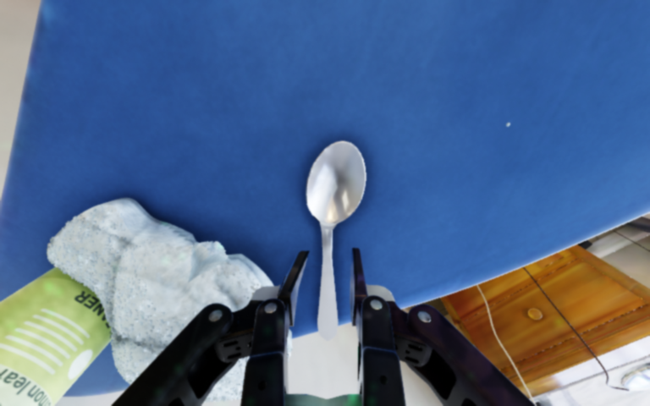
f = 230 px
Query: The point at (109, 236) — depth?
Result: 13.0 cm.
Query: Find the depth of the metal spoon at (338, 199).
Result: 14.2 cm.
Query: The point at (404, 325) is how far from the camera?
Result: 9.3 cm.
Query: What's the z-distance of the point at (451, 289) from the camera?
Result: 18.1 cm.
